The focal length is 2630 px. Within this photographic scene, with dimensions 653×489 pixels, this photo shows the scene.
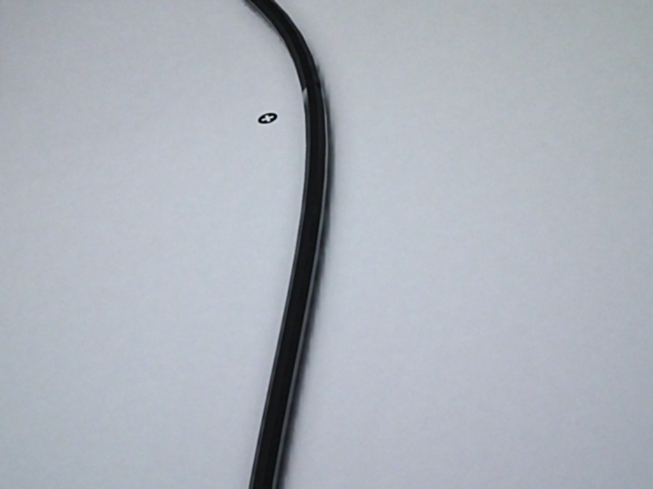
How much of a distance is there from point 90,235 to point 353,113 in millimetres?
72

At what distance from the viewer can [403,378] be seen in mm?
552

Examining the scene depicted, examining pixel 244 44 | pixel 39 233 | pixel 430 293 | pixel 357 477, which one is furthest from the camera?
pixel 244 44

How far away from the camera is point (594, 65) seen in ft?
2.093

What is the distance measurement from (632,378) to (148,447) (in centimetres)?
10.2

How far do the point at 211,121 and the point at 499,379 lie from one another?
5.67 inches

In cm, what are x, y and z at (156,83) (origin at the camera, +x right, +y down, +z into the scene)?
(-4.4, -4.2, 68.1)

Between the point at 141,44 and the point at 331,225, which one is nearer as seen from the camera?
the point at 331,225

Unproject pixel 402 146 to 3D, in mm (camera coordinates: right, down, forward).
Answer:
(18, -24, 628)

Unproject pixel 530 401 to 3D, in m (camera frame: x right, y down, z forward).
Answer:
(0.042, 0.032, 0.536)

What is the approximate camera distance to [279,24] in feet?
2.231

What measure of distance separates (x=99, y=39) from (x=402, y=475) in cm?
22.3

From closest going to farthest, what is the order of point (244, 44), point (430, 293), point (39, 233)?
point (430, 293) → point (39, 233) → point (244, 44)

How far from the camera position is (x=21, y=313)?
1.989ft

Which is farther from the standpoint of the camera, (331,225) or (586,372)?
(331,225)

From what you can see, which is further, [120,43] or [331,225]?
[120,43]

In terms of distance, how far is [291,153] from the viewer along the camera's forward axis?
0.637 metres

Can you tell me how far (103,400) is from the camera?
57.0 centimetres

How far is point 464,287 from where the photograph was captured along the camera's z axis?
0.574 metres

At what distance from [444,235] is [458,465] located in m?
0.083

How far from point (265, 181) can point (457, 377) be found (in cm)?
10.1

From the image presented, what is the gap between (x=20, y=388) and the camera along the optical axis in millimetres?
582

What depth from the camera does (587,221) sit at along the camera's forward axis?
584 millimetres
